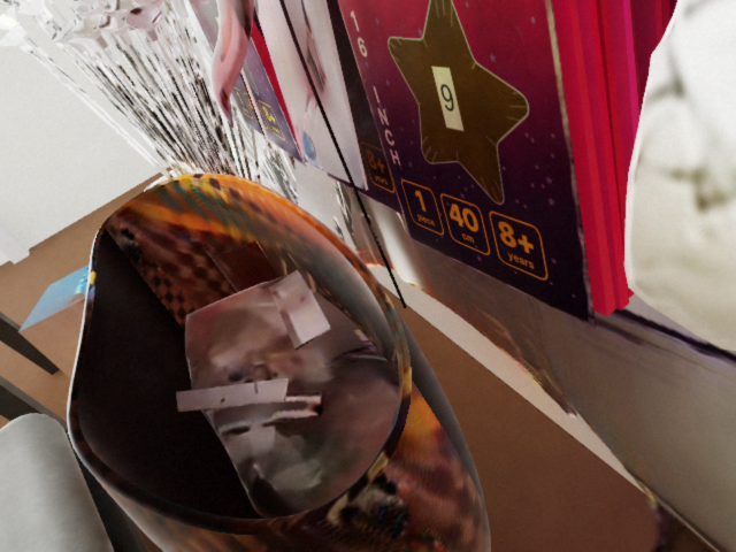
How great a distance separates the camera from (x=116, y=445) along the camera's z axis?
52.5 cm

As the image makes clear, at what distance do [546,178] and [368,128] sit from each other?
0.189 metres

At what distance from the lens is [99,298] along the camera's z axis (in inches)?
23.08

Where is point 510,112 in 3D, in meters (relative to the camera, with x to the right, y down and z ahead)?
(0.057, -0.066, 0.217)

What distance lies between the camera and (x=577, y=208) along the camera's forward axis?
0.217 meters

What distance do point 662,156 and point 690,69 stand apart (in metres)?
0.017

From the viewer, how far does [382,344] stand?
26.42 inches

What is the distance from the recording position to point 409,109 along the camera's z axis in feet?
0.920

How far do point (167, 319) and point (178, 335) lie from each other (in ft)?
0.103

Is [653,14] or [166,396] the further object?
[166,396]

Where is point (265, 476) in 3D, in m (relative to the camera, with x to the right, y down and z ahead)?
(-0.107, 0.209, 0.560)

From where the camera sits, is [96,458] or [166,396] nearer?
[96,458]

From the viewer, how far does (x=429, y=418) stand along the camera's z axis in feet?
1.231

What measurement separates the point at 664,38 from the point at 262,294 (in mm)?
640

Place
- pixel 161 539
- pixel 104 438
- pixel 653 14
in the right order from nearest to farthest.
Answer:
pixel 653 14, pixel 161 539, pixel 104 438

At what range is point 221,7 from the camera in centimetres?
34.8

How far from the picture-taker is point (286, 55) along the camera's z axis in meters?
0.396
